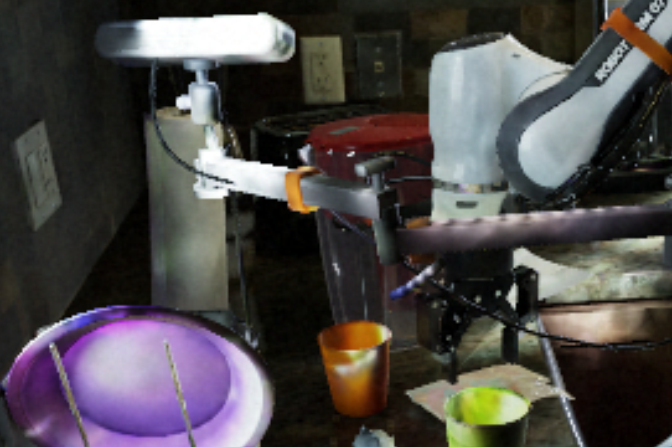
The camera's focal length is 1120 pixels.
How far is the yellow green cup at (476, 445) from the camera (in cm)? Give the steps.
Physical size ≈ 6.7 cm
Opposite edges: (449, 445), (523, 445)
Size in the image = 523 − 449 = 74 px
Distance from the camera = focal length × physical size / size in the image = 1120 × 6.7 / 74 = 101.4 cm
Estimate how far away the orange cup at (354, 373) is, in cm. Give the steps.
Physical size ≈ 10.9 cm
Opposite edges: (354, 320), (354, 417)
Size in the image = 417 − 320 = 97 px
Distance from the camera = focal length × physical size / size in the image = 1120 × 10.9 / 97 = 125.9 cm
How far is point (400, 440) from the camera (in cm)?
115.2
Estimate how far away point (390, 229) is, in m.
0.82
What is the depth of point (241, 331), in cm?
114.3
